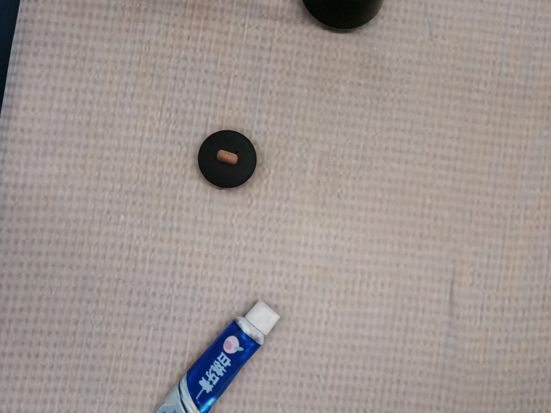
Does the black lid surpass 2.7 centimetres in width? (Y/N) Y
From where this photo was taken, how far away is the black lid? No need to be exact. Spell it out. Forty-two centimetres
